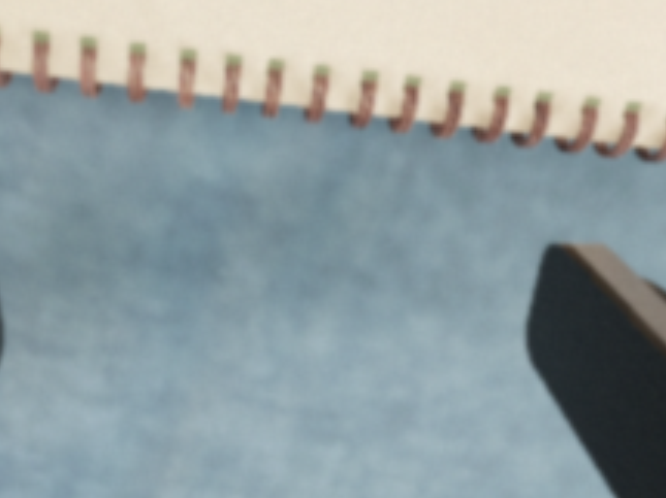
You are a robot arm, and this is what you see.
The distance from the camera to the spot at pixel [503, 115] is 4.5 in.
Seen from the camera, the spot at pixel [664, 146] lies at a depth of 4.9 in.
The spot at pixel [627, 471] appears at a camera distance of 3.3 in.
In the real scene, the spot at pixel [280, 75] and the spot at pixel [627, 471] are separated by 3.0 in, point to point.
How much farther the spot at pixel [280, 75] is than the spot at pixel [630, 366] from the camera: 1.0 in.
Measured point to point, the spot at pixel [664, 146] and the spot at pixel [503, 115] are 1.3 in apart.
The distance from the spot at pixel [264, 26] to the spot at pixel [472, 10] is 1.4 in.
